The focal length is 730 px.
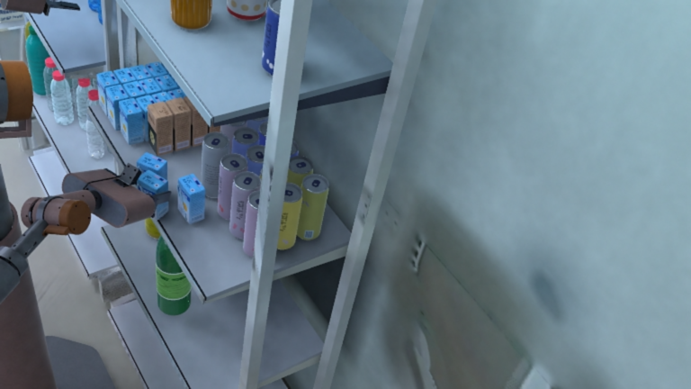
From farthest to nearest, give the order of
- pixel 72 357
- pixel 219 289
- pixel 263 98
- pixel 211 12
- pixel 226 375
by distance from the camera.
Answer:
1. pixel 72 357
2. pixel 226 375
3. pixel 219 289
4. pixel 211 12
5. pixel 263 98

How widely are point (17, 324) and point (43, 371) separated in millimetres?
247

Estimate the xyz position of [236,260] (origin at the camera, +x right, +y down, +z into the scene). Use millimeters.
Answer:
(-214, 129, 1422)

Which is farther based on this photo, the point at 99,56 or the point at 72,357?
the point at 72,357

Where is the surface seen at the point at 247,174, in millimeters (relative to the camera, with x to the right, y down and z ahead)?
(-188, -39, 1399)

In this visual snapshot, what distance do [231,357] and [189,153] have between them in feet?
1.644

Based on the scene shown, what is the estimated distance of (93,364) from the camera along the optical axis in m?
2.163

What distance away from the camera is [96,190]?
4.185 ft

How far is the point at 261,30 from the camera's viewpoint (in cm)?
123.2

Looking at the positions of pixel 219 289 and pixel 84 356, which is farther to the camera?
pixel 84 356

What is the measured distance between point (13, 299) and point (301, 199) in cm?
69.1

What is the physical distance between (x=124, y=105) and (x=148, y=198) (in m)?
0.331

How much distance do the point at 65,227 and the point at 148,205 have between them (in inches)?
8.72

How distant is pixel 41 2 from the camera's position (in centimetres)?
166.3

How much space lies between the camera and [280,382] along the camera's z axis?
2128mm

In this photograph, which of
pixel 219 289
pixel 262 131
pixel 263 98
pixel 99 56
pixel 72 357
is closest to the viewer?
pixel 263 98

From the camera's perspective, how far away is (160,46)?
3.785 ft

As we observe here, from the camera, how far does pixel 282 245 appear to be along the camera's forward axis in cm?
144.2

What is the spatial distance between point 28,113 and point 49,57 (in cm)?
146.9

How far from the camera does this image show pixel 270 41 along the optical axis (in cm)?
109.8

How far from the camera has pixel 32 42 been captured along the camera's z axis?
216.2cm

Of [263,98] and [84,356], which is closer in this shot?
[263,98]

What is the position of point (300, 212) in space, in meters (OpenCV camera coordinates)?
(-0.088, 0.034, 1.406)
